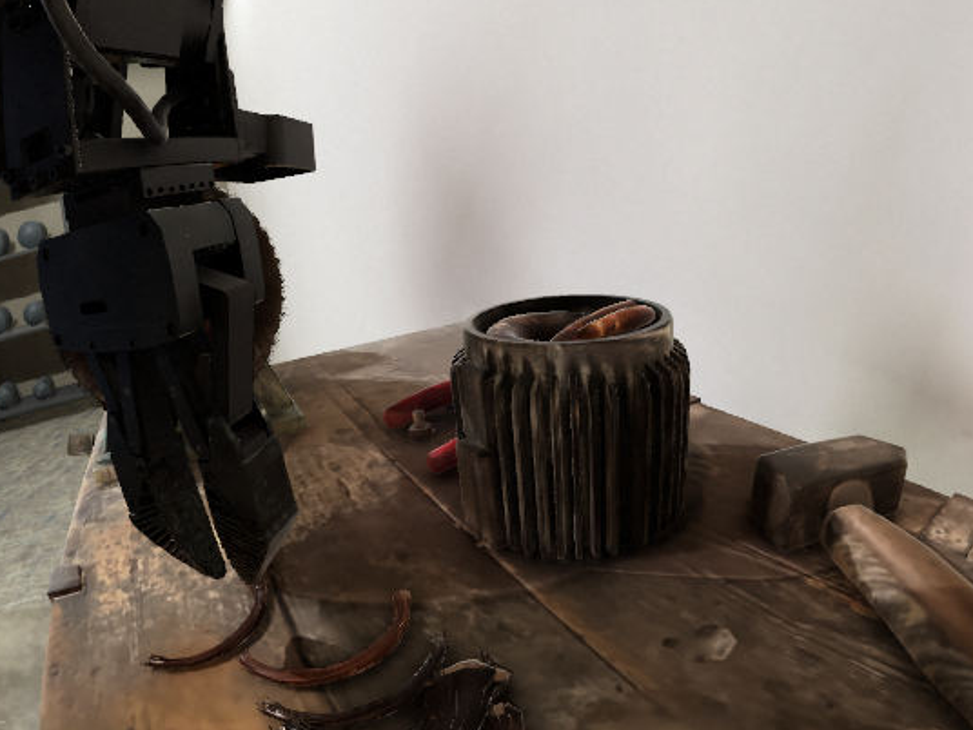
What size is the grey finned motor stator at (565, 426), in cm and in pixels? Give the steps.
Real size: about 13.2 cm
Edges: (455, 426), (689, 426)
Size in the image = 689 - 455 = 234 px
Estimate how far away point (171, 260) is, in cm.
17.5
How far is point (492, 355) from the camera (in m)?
0.295
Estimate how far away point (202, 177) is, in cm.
20.9
